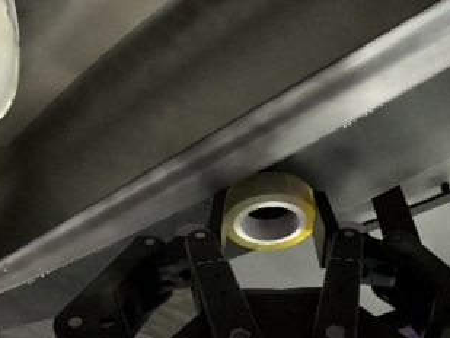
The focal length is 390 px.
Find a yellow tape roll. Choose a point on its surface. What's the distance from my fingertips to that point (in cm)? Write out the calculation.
Where the fingertips would meet: pixel (269, 207), depth ~ 19.1 cm
Yellow tape roll: pixel (258, 197), depth ~ 16.7 cm
Forward = object depth - fingertip depth = 16.7 - 19.1 = -2.4 cm
Right of the fingertips ~ -0.6 cm
Down from the fingertips ~ -1.0 cm
Distance = sqrt(forward**2 + right**2 + down**2) = sqrt((-2.4)**2 + (-0.6)**2 + (-1.0)**2) = 2.7 cm
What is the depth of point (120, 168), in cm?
20.0
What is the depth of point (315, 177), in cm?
18.6
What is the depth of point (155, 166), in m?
0.175
